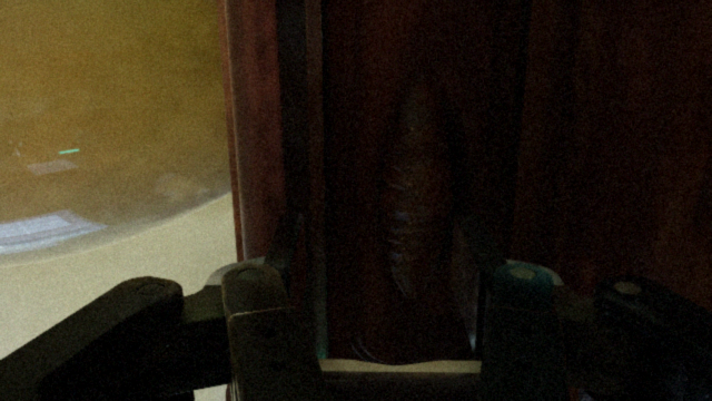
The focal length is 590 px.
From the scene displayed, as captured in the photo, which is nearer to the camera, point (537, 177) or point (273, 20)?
point (273, 20)

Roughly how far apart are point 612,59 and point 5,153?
0.931 ft

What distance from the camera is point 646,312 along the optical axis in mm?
106

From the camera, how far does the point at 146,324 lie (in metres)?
0.11

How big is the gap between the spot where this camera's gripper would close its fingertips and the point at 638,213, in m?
0.08

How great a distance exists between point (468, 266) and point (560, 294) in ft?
0.08

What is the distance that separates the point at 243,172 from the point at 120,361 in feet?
0.28

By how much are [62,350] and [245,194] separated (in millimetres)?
104

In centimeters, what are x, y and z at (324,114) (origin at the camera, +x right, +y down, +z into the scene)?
(-1.1, -3.1, 21.2)

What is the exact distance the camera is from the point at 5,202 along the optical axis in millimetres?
316

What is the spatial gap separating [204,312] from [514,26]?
0.15 m

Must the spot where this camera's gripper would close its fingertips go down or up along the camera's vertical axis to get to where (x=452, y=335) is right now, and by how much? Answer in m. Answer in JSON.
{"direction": "down", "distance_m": 0.042}

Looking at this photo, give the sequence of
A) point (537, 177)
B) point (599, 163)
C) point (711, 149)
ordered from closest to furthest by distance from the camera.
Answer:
point (711, 149), point (599, 163), point (537, 177)

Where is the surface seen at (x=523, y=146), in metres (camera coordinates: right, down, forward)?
(0.063, -0.020, 0.223)

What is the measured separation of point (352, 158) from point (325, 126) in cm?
1.5

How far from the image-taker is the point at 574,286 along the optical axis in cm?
21.9

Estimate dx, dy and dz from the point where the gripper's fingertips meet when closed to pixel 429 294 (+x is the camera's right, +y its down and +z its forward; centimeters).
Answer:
(2.3, 2.4, 6.6)

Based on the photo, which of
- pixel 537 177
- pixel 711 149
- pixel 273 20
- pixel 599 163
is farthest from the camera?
pixel 537 177

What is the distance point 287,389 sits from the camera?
0.08 m

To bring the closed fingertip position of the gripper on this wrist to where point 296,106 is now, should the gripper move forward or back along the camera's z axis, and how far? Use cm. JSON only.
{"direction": "forward", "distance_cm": 3.6}

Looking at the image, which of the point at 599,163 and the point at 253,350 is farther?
the point at 599,163

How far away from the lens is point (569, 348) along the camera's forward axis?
4.72 inches

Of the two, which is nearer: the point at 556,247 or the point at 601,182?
the point at 601,182

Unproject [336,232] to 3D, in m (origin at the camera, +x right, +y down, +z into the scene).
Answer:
(-0.007, 0.012, 0.226)

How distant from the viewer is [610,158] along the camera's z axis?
0.19 m

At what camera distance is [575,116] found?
21.2 centimetres

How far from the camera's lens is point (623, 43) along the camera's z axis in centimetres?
18.2
